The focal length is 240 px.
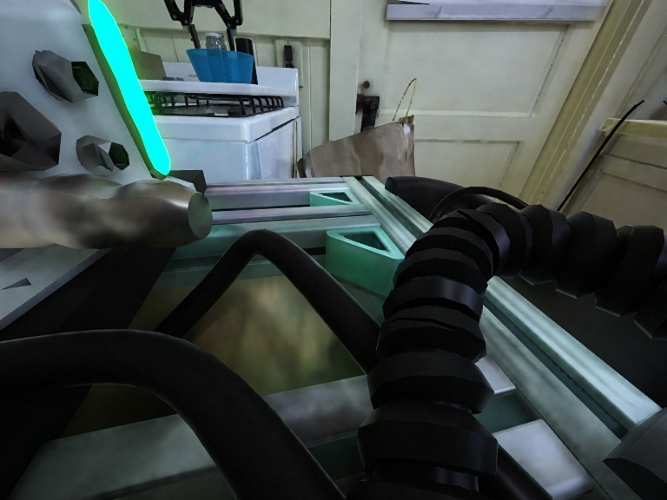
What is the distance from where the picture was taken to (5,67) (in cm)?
7.8

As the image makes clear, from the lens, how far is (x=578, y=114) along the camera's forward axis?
907 millimetres

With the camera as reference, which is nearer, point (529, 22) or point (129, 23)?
point (129, 23)

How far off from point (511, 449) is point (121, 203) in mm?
121

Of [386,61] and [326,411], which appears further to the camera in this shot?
[386,61]

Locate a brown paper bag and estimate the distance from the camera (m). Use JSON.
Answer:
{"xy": [346, 157], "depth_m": 0.562}

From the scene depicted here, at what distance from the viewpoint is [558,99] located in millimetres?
946

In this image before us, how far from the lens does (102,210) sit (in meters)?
0.066

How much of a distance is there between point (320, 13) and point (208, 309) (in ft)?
3.021

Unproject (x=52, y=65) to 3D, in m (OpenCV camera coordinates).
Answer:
(-0.103, -0.068, 0.087)

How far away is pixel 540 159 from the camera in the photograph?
1.079 metres

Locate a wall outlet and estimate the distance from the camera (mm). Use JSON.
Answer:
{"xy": [298, 55], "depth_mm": 751}

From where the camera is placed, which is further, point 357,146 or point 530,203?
point 530,203

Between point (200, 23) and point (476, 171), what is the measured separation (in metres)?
1.166

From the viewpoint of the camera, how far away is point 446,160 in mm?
1070

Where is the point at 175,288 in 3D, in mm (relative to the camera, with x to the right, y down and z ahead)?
(-101, 25, 152)

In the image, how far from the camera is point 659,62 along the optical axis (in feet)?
2.555

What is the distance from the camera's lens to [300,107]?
0.835 meters

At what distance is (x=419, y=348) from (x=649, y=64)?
1407 millimetres
